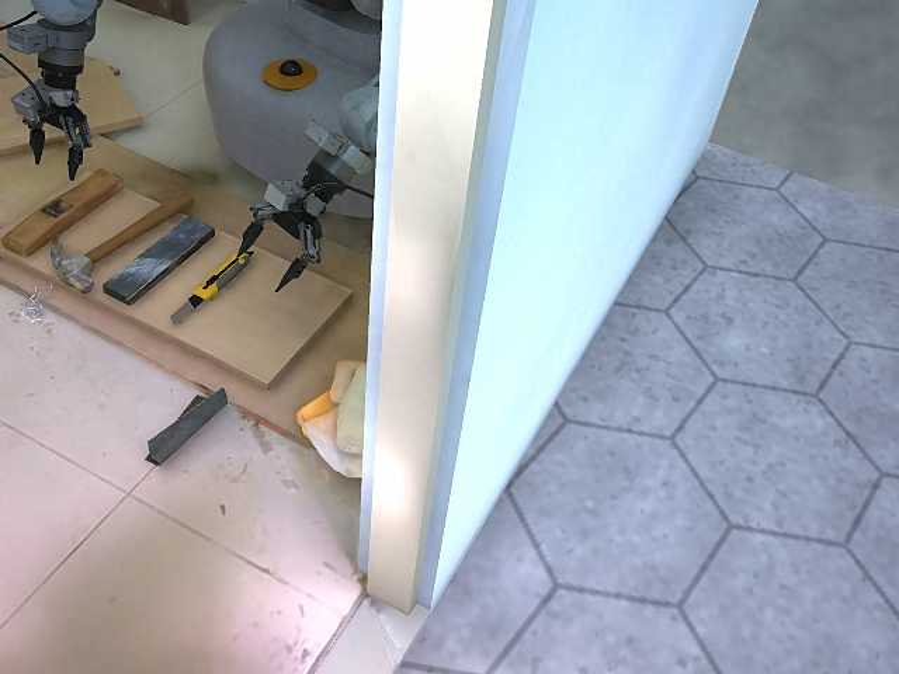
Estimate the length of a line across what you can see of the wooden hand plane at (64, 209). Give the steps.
Actual size ≈ 24.3 cm
Edge pixels: (9, 249), (115, 174)
Apparent size = √((115 - 9)² + (249 - 174)²) = 130 px
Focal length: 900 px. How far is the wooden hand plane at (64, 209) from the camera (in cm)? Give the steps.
Depth = focal length × actual size / apparent size = 900 × 24.3 / 130 = 168.2 cm
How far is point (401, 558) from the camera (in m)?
1.10
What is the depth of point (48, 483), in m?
1.28
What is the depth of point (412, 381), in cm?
86.6
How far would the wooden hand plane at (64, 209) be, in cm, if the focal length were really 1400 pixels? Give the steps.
Depth = focal length × actual size / apparent size = 1400 × 24.3 / 130 = 261.7 cm
